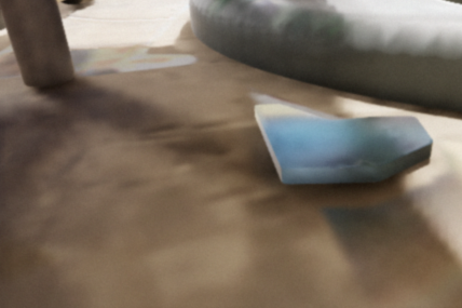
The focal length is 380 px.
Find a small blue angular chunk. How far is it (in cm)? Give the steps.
Position in the image: (303, 143)
Edges: (266, 143), (432, 143)
Size in pixels = 432 − 266 = 166 px
True size ≈ 4.7 cm
Depth = focal length × true size / size in pixels = 380 × 4.7 / 166 = 10.8 cm
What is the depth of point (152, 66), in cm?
19.9
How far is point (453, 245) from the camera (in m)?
0.081
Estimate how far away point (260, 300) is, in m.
0.070
